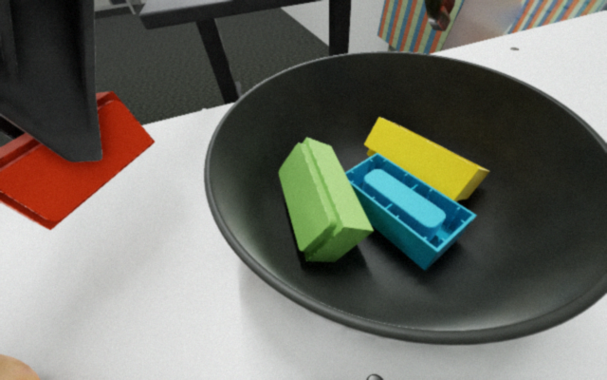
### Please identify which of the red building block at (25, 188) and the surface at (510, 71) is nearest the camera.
Of the red building block at (25, 188) and the surface at (510, 71), the one in front from the camera's view is the red building block at (25, 188).

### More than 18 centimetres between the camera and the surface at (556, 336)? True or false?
False.

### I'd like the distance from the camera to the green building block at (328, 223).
The green building block at (328, 223) appears at a camera distance of 10.9 centimetres.

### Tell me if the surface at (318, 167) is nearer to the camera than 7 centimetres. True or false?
False.

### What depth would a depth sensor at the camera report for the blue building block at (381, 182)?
Measured from the camera, the blue building block at (381, 182) is 14.0 centimetres away.

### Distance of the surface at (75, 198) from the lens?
From where the picture was taken, the surface at (75, 198) is about 11.2 centimetres away.

